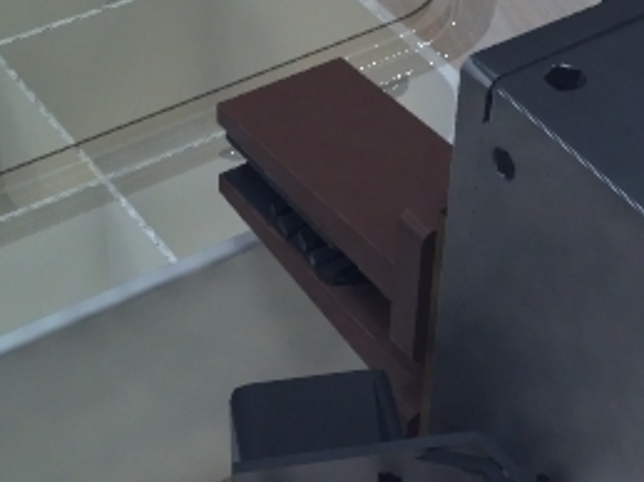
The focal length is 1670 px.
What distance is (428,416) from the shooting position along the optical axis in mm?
251

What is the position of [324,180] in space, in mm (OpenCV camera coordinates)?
(0, -10, 278)

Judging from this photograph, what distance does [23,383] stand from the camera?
0.316 meters

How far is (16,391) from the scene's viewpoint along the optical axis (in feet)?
1.038

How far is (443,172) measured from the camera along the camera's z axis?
27.9 cm

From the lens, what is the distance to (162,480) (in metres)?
0.365

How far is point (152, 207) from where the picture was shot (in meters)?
0.394

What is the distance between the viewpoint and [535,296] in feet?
0.696

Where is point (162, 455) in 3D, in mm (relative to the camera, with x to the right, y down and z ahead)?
(-33, 45, 359)

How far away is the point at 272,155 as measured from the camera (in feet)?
0.933

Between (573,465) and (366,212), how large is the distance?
67 mm

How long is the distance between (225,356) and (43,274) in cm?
6.0

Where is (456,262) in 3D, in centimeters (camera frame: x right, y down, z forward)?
(1.8, 0.3, 22.6)

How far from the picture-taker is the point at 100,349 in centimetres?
32.3
